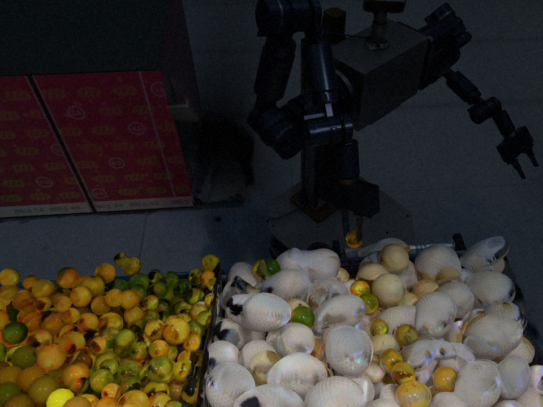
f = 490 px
Prompt: How far is the mandarin at pixel (180,329) located from the white net-wrapped fruit at pixel (267,316)? A rough figure will do.
Response: Roughly 9 in.

Prompt: Give me the range from the camera to the bare pear at pixel (387,289). A rough figure will do.
Response: 46 in from the camera.

Prompt: Find the distance between the spot at pixel (321,42) and the camera. A rough figure will do.
Response: Its depth is about 44 in.

Prompt: Length of the straight line joining the spot at pixel (321,53) and the bare pear at pixel (387,289)? A rough figure will do.
Response: Looks like 23 in.

Prompt: I want to know how far the white net-wrapped fruit at pixel (267,316) is from the camera. A rough figure will do.
Response: Around 40 in.

